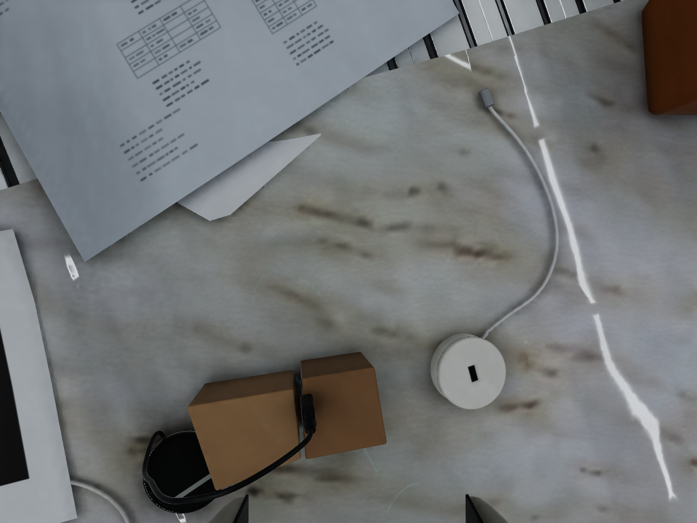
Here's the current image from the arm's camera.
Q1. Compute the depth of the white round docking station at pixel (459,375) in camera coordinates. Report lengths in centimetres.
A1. The distance from the camera to the white round docking station at pixel (459,375) is 31.7 centimeters.

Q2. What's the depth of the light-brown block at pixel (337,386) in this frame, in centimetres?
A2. The light-brown block at pixel (337,386) sits 27.0 centimeters from the camera.

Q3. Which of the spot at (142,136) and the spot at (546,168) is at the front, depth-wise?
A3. Between the spot at (546,168) and the spot at (142,136), the nearer to the camera turns out to be the spot at (142,136).

